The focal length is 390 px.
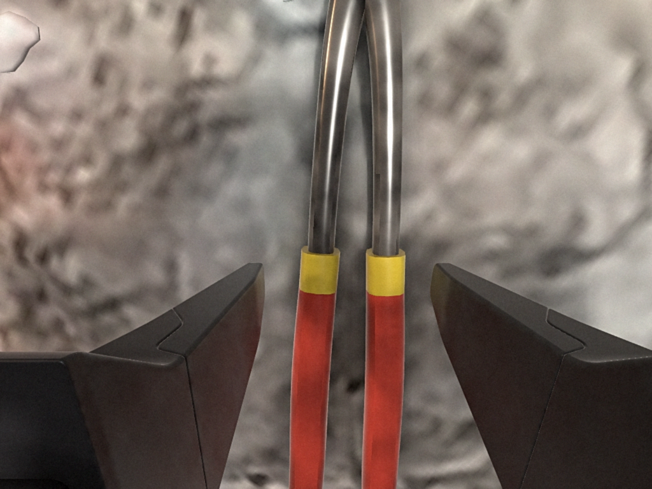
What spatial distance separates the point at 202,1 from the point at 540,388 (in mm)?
130

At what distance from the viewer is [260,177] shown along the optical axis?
12.2 cm

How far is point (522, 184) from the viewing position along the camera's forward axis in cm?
12.3

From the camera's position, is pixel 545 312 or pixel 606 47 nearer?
pixel 545 312

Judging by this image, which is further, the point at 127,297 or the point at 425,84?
the point at 127,297

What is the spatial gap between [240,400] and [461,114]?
0.100 meters

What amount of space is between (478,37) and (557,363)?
0.093 metres

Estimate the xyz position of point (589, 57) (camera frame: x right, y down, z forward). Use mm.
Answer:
(74, -53, 112)

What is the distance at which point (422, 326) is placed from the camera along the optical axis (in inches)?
5.50

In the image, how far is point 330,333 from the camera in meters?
0.124

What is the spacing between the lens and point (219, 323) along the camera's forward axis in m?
0.071

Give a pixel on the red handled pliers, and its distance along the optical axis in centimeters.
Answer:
[378, 367], 12.4 centimeters

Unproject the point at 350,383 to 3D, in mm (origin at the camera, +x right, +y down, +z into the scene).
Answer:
(9, 51, 145)

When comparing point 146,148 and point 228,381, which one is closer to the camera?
point 228,381

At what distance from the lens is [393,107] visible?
0.109m

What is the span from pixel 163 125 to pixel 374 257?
0.080m

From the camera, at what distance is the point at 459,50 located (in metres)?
0.114

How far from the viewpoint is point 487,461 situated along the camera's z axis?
147 millimetres
